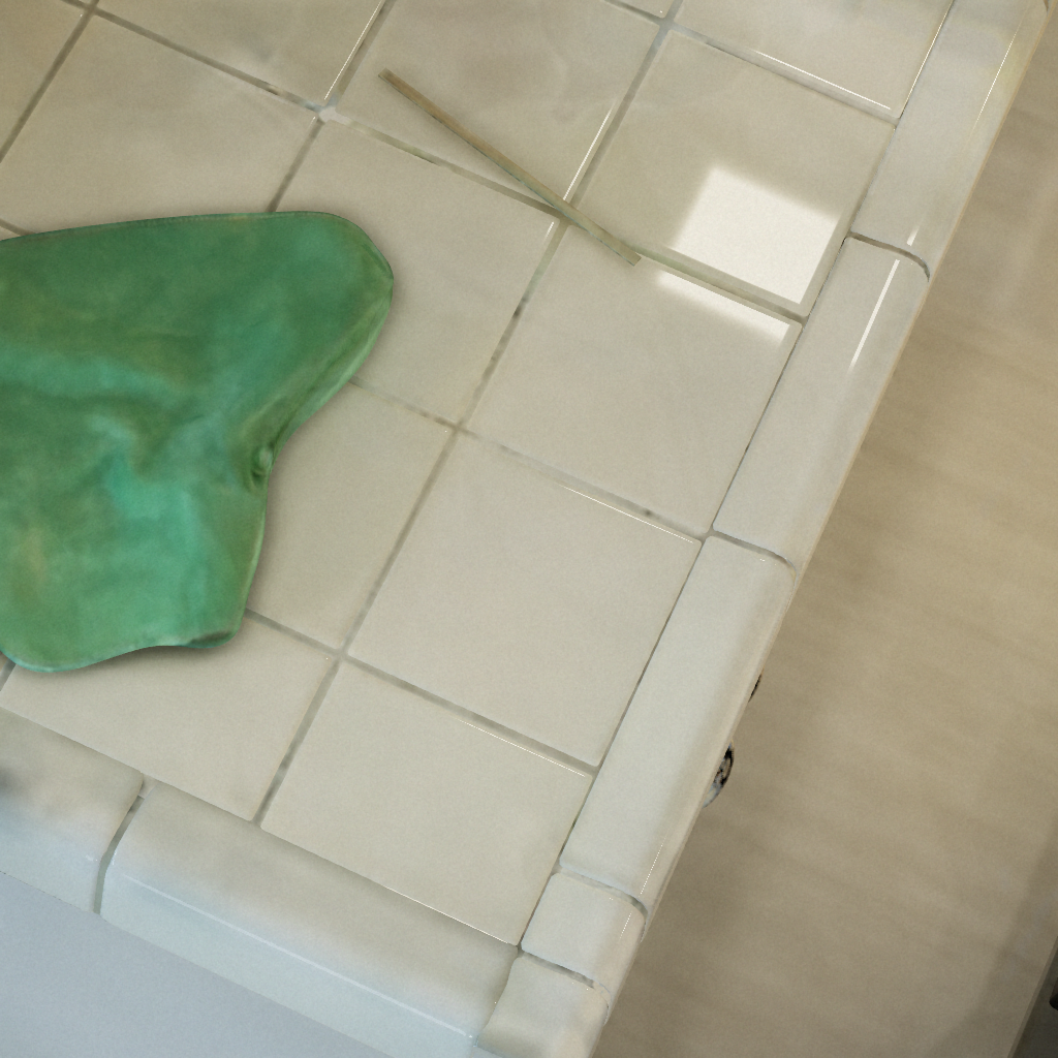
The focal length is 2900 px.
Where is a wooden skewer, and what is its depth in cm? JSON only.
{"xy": [602, 232], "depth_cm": 122.8}
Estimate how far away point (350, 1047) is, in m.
1.216
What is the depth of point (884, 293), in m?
1.230
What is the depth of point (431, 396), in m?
1.188
